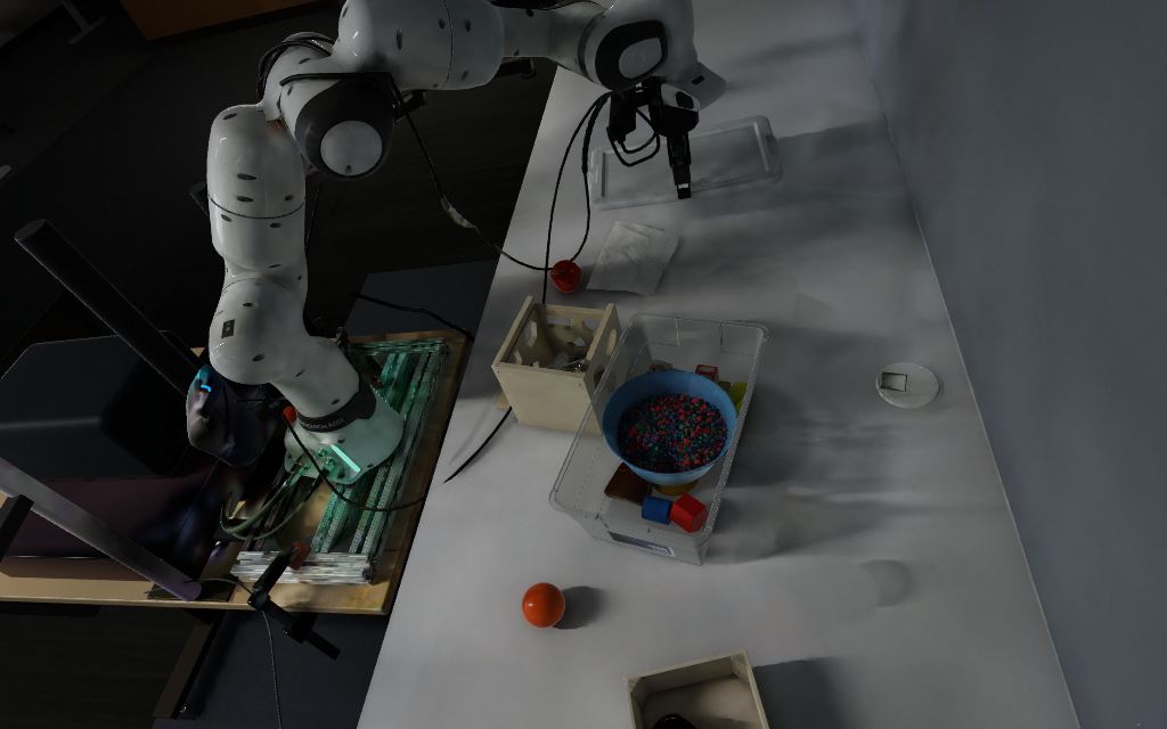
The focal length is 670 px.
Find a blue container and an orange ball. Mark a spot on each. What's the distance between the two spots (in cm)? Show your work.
Blue container: at (617, 425), depth: about 92.1 cm
Orange ball: at (535, 608), depth: about 79.5 cm
Offset across the image: about 23.0 cm
Depth offset = 92.1 - 79.5 = 12.6 cm
Distance = sqrt(offset across the image^2 + depth offset^2) = sqrt(23.0^2 + 12.6^2) = 26.2 cm
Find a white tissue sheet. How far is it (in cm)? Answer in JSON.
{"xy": [626, 253], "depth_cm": 125.0}
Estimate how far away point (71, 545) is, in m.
1.14
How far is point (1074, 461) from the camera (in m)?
0.61
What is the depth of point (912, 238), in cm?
110.8
